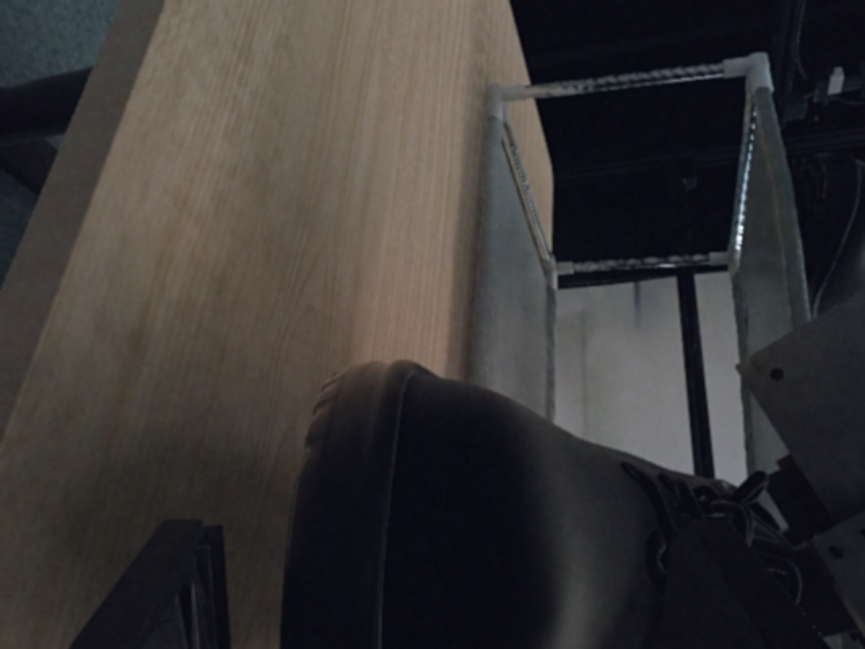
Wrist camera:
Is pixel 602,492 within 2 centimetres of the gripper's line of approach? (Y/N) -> N
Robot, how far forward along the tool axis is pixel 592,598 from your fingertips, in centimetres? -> about 2.1 centimetres
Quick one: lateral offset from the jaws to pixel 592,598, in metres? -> right 0.030 metres
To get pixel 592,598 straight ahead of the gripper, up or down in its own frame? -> down
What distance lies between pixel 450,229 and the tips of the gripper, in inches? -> about 12.7 inches
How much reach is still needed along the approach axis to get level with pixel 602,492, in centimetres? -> about 3.8 centimetres
